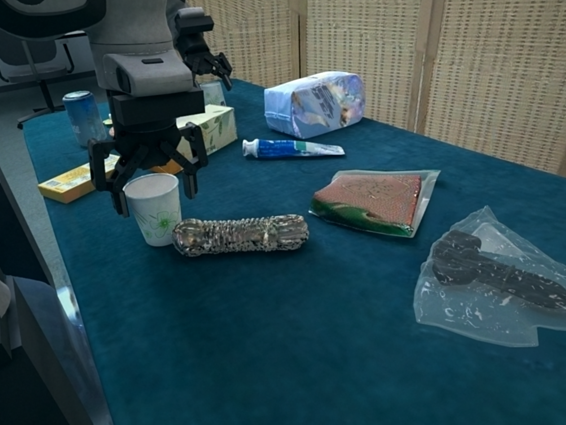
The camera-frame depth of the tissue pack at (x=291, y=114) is 81.4 centimetres.
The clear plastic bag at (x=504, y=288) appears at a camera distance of 39.5 centimetres.
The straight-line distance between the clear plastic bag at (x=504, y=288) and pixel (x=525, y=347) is 5.8 centimetres.
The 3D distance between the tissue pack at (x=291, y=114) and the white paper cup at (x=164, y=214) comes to 40.4 centimetres.
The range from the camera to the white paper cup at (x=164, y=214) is 51.4 centimetres.
